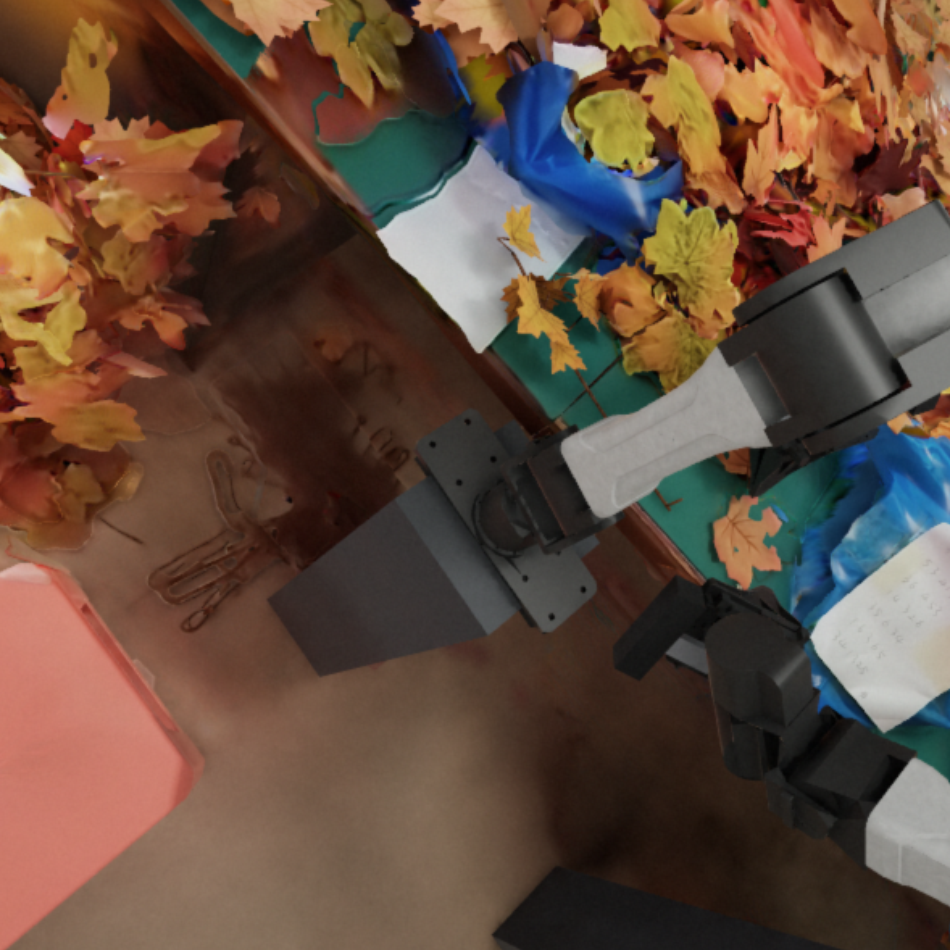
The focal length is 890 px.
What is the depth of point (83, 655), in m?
0.836
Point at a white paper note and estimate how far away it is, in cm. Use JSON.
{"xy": [895, 633], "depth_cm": 85.7}
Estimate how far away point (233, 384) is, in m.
1.433
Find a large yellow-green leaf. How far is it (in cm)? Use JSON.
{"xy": [676, 252], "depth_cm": 88.0}
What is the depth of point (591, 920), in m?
1.209
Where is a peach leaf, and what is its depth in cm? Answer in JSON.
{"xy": [733, 526], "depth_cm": 88.9}
